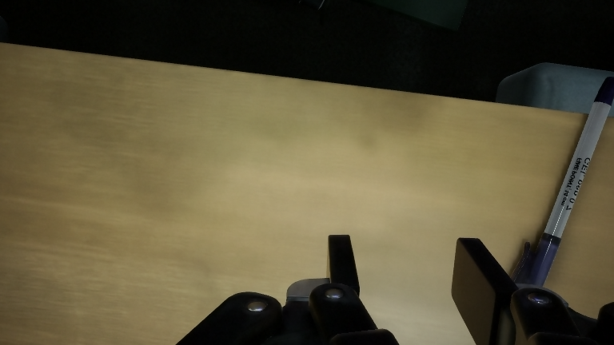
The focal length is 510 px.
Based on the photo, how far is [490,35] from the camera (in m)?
0.992

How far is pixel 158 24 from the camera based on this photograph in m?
1.021

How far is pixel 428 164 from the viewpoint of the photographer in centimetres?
27.2

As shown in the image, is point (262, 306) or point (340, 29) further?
point (340, 29)

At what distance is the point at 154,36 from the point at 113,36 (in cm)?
8.5

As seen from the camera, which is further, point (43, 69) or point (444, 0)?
point (444, 0)

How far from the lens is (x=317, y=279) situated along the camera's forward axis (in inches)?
5.49

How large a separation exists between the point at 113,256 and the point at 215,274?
0.057m

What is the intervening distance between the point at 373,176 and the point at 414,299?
70 millimetres

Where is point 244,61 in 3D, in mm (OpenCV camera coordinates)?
(-126, -223, 1017)

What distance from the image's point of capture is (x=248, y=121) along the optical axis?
27.5 centimetres

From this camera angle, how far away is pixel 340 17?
1.004 metres

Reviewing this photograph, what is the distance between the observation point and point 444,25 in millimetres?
902

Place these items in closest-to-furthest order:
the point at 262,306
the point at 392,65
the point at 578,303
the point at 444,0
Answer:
the point at 262,306
the point at 578,303
the point at 444,0
the point at 392,65

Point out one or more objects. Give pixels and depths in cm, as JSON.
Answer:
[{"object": "pen", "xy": [546, 251], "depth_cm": 26.1}]

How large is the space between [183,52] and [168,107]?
2.600 ft

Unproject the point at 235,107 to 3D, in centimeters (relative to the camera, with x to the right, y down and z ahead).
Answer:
(-3.9, -3.5, 27.5)

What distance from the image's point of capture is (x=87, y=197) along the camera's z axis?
27.9 cm
